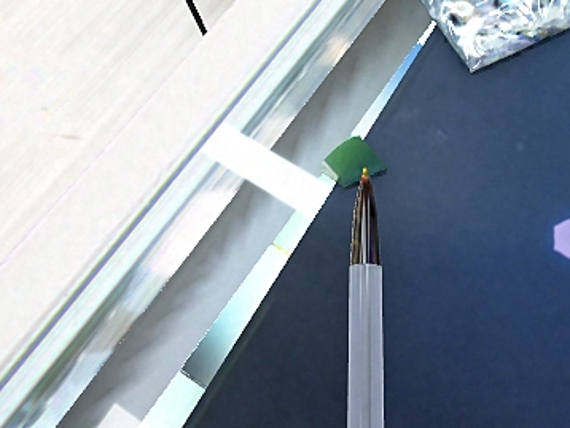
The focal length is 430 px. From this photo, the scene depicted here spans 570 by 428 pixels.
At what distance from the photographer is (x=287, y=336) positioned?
0.485 ft

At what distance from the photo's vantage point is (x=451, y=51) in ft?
0.57

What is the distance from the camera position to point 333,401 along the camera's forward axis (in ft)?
0.45

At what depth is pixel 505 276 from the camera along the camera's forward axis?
0.461 feet

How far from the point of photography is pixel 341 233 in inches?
6.18

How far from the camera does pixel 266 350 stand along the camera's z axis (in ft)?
0.48

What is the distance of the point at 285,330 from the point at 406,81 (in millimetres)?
110

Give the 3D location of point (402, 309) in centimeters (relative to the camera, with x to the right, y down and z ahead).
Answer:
(4.2, 3.4, 14.4)

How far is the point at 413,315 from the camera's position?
0.14 m

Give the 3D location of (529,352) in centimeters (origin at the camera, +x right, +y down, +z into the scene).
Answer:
(8.4, 4.7, 13.1)

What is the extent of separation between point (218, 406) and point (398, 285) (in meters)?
0.07

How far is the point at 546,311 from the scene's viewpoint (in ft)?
0.44

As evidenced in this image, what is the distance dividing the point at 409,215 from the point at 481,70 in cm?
7.1

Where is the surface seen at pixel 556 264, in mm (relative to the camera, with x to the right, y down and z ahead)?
(99, 18, 138)

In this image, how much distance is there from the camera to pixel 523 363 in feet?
0.43
